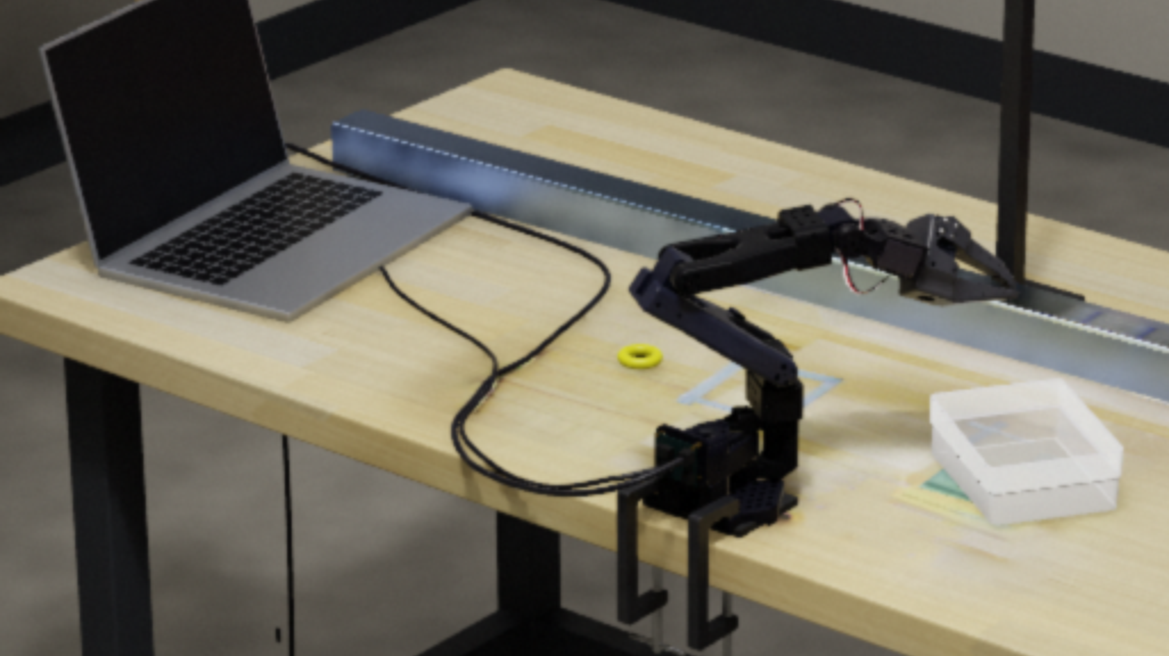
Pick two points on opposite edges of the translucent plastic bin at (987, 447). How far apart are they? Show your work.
Real span ~ 15.2 cm
Opposite edges: (939, 462), (1116, 440)
Span in the image = sqrt((1116 - 939)**2 + (462 - 440)**2) = 178 px
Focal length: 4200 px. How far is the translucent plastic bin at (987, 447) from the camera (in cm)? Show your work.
Distance = focal length * real span / span in the image = 4200 * 15.2 / 178 = 358.7 cm
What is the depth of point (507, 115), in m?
4.227
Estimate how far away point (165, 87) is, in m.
3.913
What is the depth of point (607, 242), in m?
3.904
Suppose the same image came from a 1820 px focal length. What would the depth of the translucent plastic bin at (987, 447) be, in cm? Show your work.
Distance = focal length * real span / span in the image = 1820 * 15.2 / 178 = 155.4 cm
